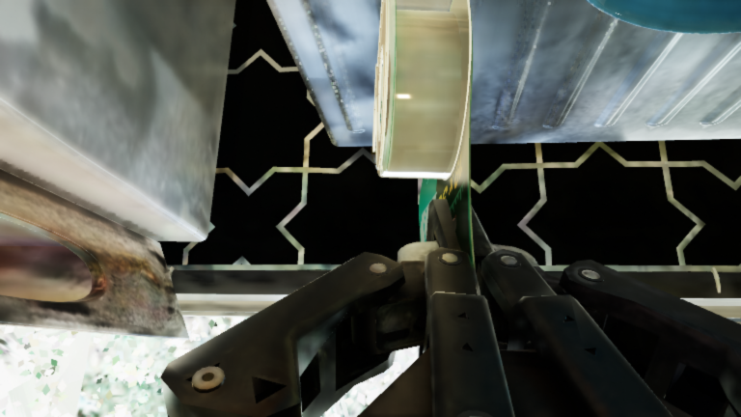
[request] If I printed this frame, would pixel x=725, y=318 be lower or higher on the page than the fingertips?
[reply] lower
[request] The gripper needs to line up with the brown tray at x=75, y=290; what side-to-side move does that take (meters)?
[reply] 0.236 left
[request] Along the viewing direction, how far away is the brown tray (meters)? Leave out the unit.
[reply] 0.368
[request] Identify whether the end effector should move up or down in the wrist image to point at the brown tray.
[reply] down
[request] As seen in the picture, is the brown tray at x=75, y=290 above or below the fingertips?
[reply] below
